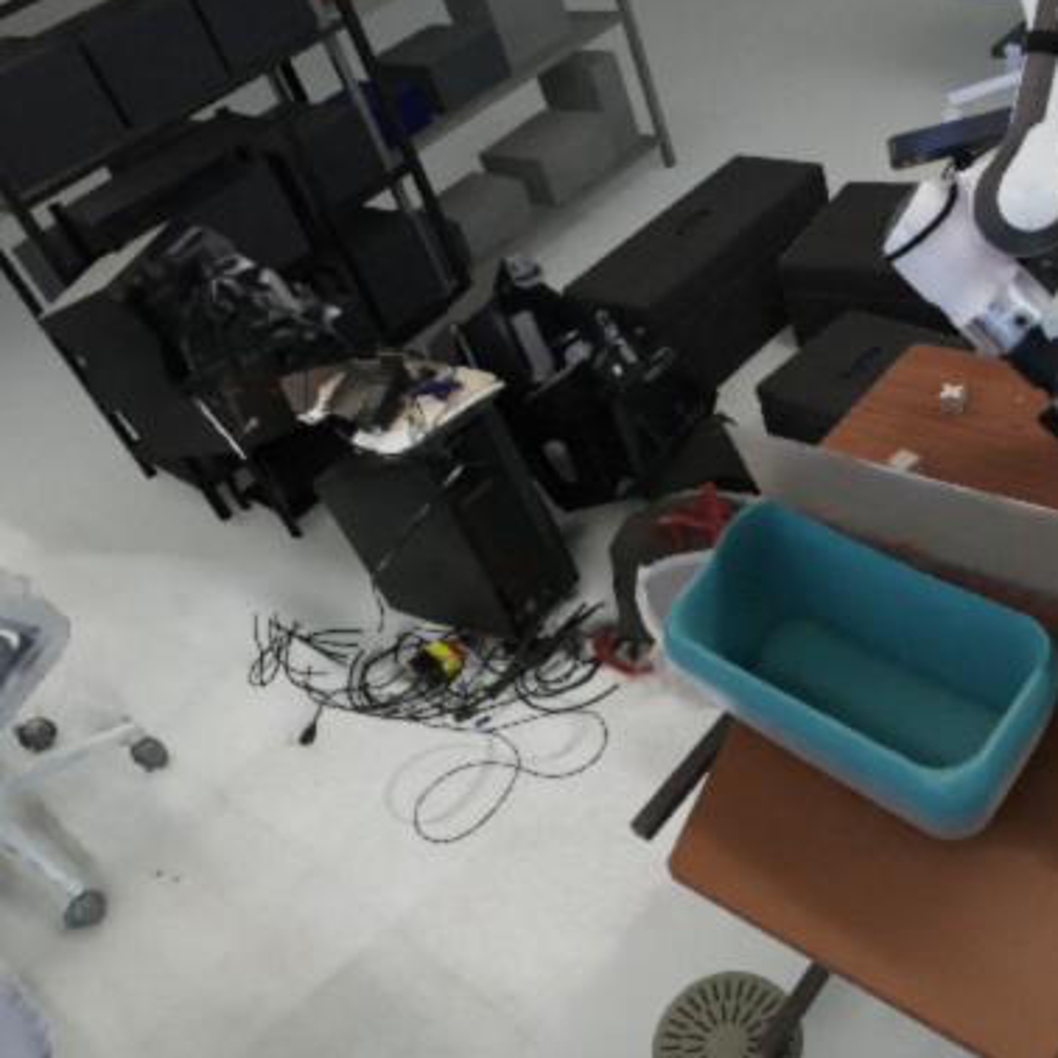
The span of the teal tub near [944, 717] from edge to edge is 0.7 ft.
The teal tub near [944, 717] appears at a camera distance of 4.2 ft.
